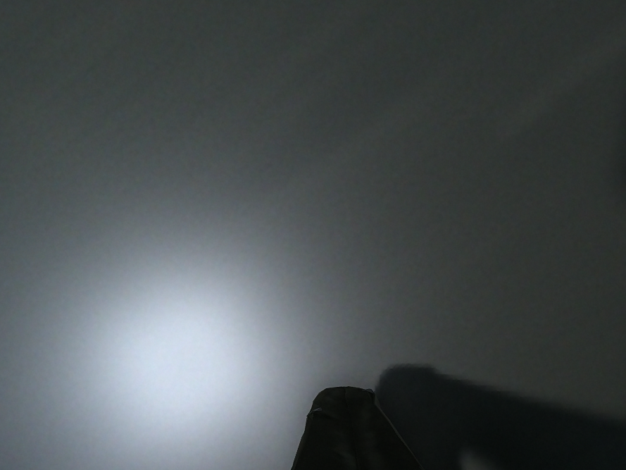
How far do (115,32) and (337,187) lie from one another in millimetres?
55

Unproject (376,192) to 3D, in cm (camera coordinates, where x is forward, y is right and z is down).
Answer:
(11.7, 1.1, -0.7)

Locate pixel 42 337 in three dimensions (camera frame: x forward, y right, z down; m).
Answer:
(0.124, -0.051, 0.019)

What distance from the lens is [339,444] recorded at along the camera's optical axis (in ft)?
0.25

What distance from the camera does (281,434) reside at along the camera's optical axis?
0.11 meters

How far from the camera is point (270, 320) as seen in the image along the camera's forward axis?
11.7cm

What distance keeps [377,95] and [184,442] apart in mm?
71

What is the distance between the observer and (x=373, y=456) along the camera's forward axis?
0.238ft

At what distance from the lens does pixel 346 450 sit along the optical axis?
0.07 metres

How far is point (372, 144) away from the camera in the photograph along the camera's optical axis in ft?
0.39

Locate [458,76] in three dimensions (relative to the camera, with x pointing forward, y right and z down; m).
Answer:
(0.117, 0.026, -0.028)

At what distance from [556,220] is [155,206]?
7.2 cm

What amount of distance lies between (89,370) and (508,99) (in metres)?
0.09

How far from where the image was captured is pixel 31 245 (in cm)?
12.6

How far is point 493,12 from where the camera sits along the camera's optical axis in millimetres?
117

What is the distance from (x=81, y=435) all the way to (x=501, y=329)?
3.05 inches

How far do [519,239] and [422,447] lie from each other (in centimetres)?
3.8

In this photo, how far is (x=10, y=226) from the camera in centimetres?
12.8
